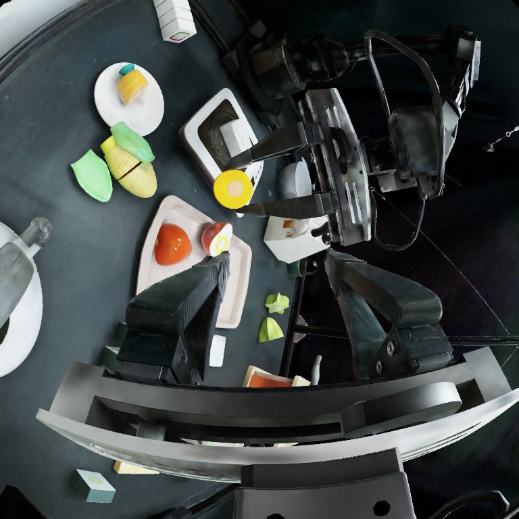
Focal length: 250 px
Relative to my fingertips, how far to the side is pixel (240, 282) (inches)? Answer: left by 1.7 inches
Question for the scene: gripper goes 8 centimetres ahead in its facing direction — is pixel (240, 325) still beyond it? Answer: yes
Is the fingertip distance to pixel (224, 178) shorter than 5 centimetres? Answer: no
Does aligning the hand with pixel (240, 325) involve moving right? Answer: no
